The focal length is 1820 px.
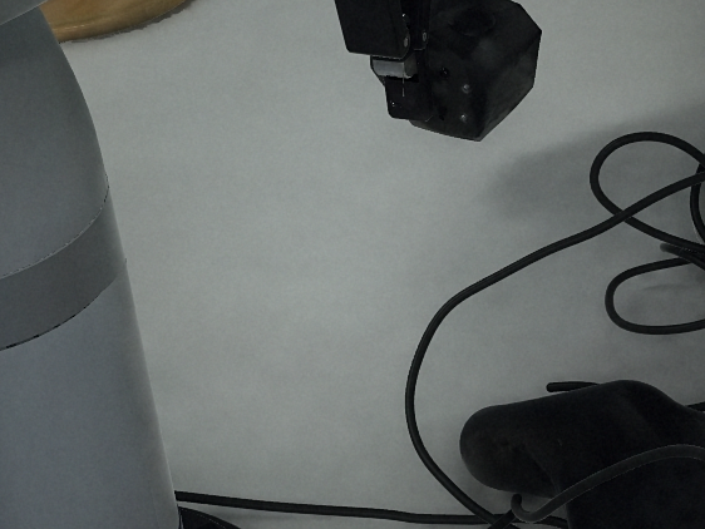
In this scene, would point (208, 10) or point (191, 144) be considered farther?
point (208, 10)

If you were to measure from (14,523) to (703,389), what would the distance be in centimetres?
31.7

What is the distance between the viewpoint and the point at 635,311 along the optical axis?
0.80 m

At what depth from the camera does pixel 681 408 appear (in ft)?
2.17

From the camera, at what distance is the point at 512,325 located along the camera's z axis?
79.7cm

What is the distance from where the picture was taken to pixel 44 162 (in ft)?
1.68

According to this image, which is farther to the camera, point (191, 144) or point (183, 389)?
point (191, 144)

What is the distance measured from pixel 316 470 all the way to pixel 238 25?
0.42 m

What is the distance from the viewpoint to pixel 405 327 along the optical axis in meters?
0.80

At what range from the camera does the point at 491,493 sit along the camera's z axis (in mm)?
705

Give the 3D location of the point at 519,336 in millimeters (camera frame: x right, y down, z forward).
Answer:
(73, 31, 789)

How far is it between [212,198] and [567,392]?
29.3cm

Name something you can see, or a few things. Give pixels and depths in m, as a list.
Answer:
- small black block (478, 69): 0.827 m

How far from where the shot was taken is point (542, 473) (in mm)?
665

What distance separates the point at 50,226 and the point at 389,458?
0.833ft

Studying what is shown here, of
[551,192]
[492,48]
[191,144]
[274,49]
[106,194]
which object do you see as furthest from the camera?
[274,49]

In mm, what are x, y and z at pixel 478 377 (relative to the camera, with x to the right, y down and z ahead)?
(53, 48, 768)

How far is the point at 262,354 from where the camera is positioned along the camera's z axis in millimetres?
798
